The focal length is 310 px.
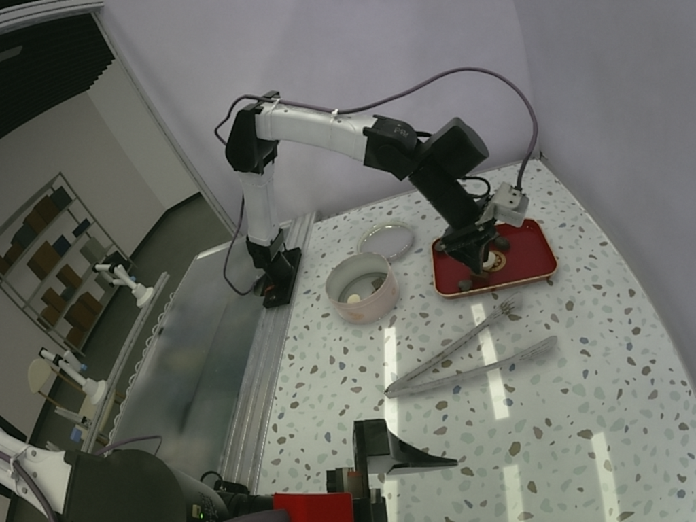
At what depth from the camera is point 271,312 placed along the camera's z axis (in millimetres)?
722

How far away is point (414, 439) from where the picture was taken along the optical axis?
1.281 feet

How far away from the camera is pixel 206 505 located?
102 mm

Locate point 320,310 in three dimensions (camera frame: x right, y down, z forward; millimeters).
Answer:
(-59, 106, 665)

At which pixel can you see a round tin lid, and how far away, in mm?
(393, 246), 720 mm

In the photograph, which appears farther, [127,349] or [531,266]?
[127,349]

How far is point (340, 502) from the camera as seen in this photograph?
80 millimetres

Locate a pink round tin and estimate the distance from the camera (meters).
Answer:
(353, 279), 0.684 meters

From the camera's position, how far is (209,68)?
68.7 cm

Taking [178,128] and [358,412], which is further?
[178,128]

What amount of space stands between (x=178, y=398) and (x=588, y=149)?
1.082 meters

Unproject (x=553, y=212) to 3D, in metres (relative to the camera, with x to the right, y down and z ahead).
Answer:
(0.455, -0.108, 0.581)

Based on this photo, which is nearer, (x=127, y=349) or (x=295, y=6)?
(x=295, y=6)

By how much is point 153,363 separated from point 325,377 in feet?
1.912

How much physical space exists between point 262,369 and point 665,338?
0.751 metres

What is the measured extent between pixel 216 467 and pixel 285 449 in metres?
0.155

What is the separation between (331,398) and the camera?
496 mm

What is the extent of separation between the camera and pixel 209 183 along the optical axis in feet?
3.117

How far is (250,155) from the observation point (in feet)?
1.555
